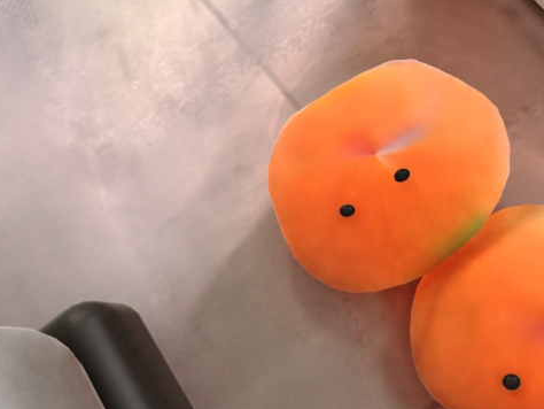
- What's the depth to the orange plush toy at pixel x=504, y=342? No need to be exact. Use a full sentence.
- The orange plush toy at pixel x=504, y=342 lies at roughly 21cm from the camera.
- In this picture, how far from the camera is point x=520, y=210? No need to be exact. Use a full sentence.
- Point x=520, y=210 appears at a camera distance of 25cm.
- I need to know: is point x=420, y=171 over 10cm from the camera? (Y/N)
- Y
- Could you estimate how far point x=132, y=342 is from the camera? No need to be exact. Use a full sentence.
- The camera sees point x=132, y=342 at a depth of 25cm.
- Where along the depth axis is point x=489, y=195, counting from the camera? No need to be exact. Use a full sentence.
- The distance from the camera to point x=489, y=195 comes out to 23cm.
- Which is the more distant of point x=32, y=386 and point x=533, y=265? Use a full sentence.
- Of point x=32, y=386 and point x=533, y=265, the one with the larger depth is point x=533, y=265.
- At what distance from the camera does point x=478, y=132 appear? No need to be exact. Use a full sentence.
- Looking through the camera, point x=478, y=132 is about 23cm away.
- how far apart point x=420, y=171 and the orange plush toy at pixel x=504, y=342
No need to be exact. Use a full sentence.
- From point x=420, y=171 to the orange plush toy at pixel x=504, y=342 it is 9cm.
